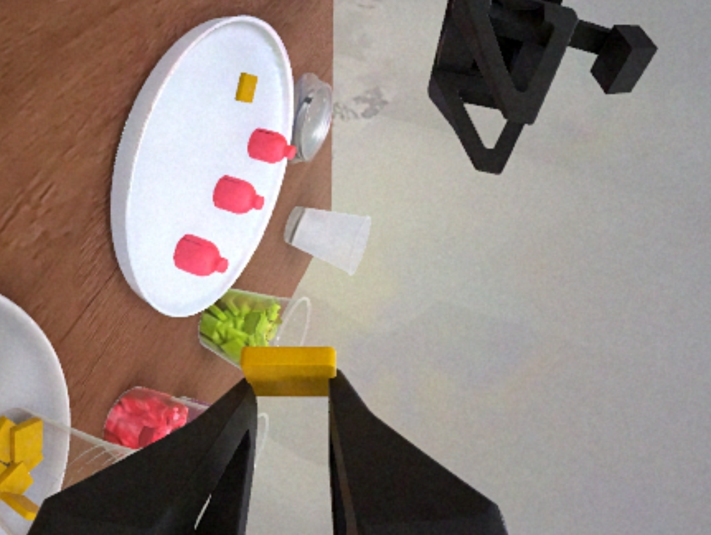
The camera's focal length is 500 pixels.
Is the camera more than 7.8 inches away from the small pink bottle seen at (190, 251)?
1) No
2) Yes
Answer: 2)
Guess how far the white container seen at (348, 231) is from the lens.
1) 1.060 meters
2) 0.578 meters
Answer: 2)
